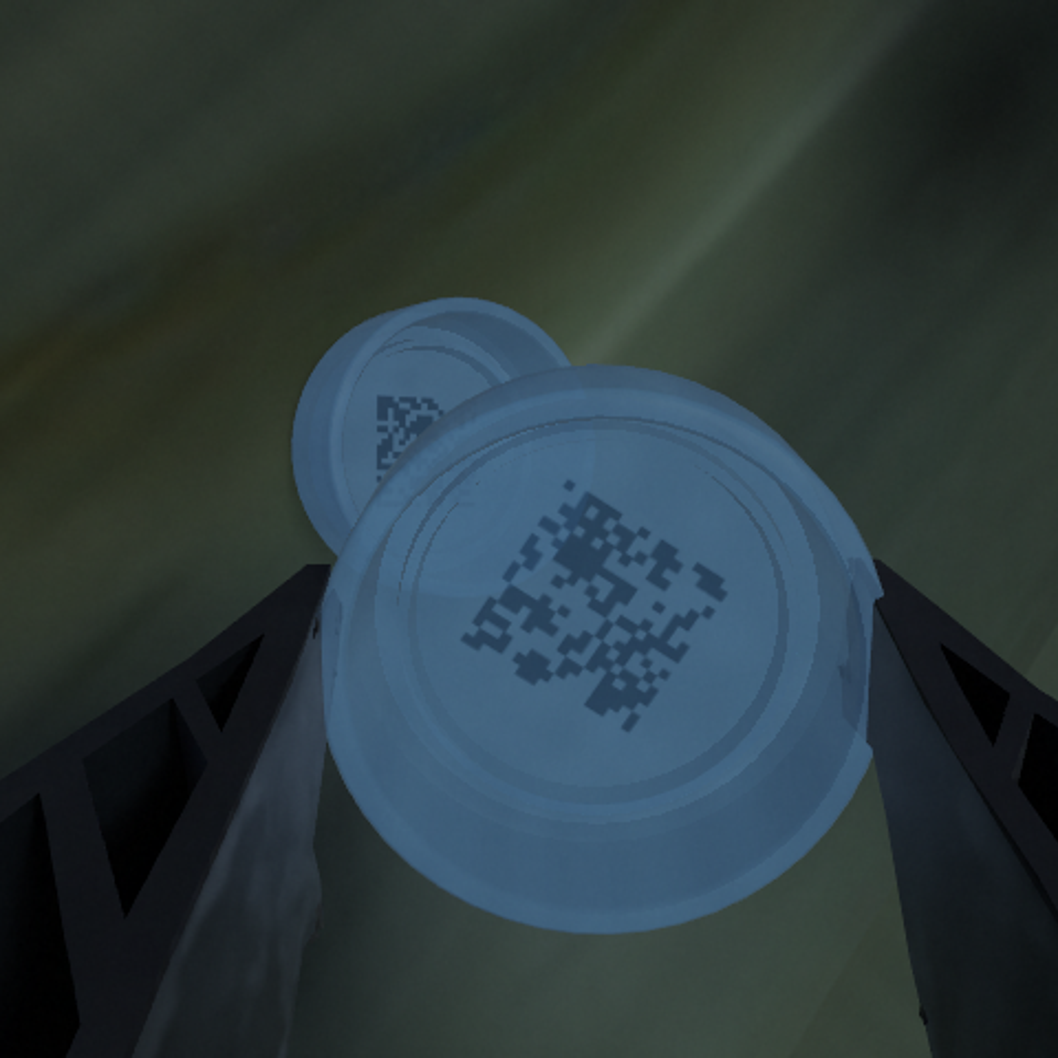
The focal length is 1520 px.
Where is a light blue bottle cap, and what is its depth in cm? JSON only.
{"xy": [640, 543], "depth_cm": 9.5}
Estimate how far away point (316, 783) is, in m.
0.083
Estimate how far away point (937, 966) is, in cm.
7.3
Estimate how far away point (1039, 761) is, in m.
0.074
